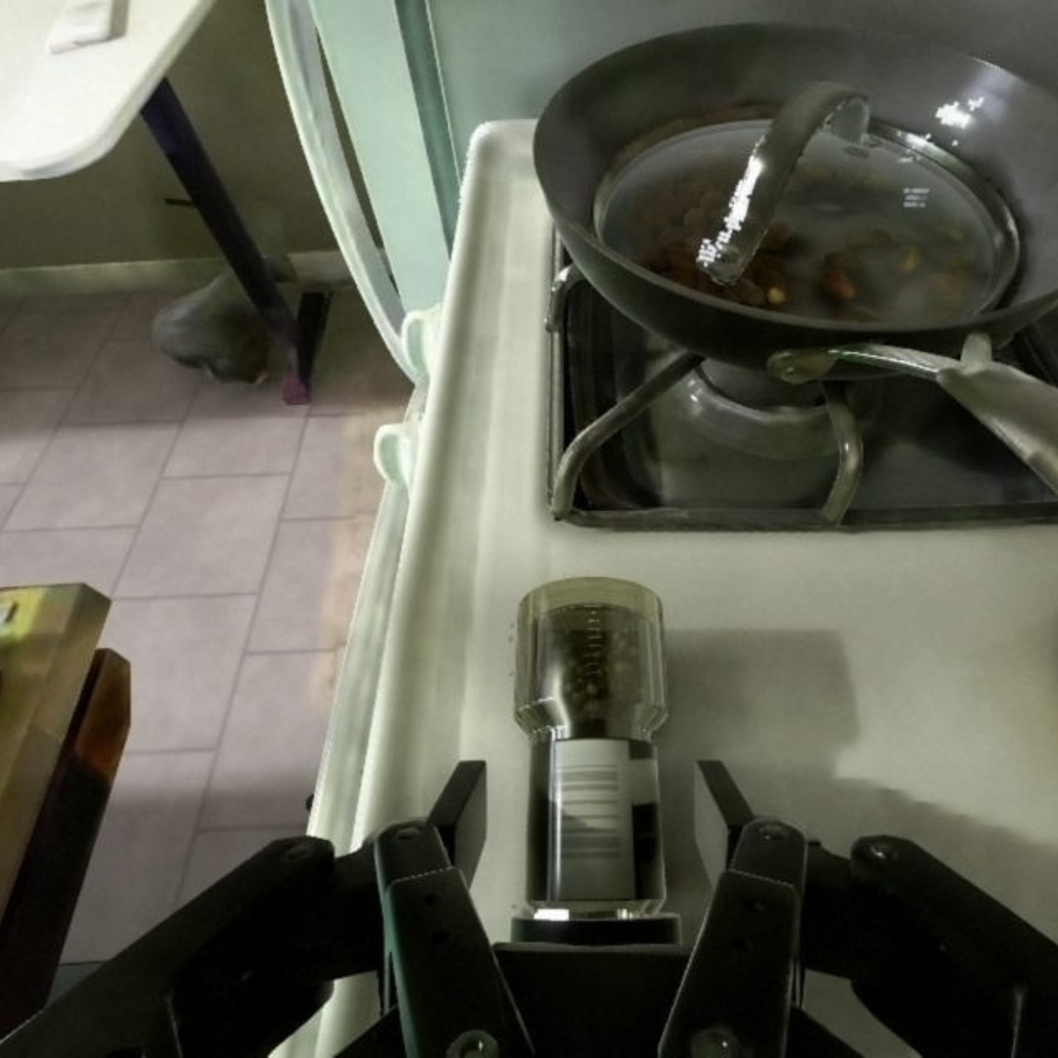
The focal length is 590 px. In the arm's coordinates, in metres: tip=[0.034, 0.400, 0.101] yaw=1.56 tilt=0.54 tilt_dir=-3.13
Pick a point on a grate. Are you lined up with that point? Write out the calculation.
Grate: at (852, 460)
Where the gripper would land: (588, 796)
Error right in the image ≈ 0.089 m
Error up in the image ≈ 0.102 m
Image right, in the arm's axes = (cos(yaw), sin(yaw)) = (cos(1.56), sin(1.56)) = (0.011, 1.000)
Image up, in the arm's axes = (-sin(yaw), cos(yaw)) = (-1.000, 0.011)
Move = error right * image right + error up * image up = 0.089 * (0.011, 1.000) + 0.102 * (-1.000, 0.011) = (-0.101, 0.090) m
New position = tip + move = (0.034, 0.400) + (-0.101, 0.090) = (-0.067, 0.490) m
Distance to move = sqrt((-0.101)^2 + 0.090^2) = 0.135 m
Lined up (within 0.02 m)? 0.135 >= 0.02, so no
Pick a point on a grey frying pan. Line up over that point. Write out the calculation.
Grey frying pan: at (984, 111)
Where the gripper would land: (588, 796)
Error right in the image ≈ 0.167 m
Error up in the image ≈ 0.259 m
Image right, in the arm's axes = (cos(yaw), sin(yaw)) = (cos(1.56), sin(1.56)) = (0.011, 1.000)
Image up, in the arm's axes = (-sin(yaw), cos(yaw)) = (-1.000, 0.011)
Move = error right * image right + error up * image up = 0.167 * (0.011, 1.000) + 0.259 * (-1.000, 0.011) = (-0.257, 0.170) m
New position = tip + move = (0.034, 0.400) + (-0.257, 0.170) = (-0.223, 0.570) m
Distance to move = sqrt((-0.257)^2 + 0.170^2) = 0.308 m
Lined up before the move (within 0.02 m)? 0.308 >= 0.02, so no
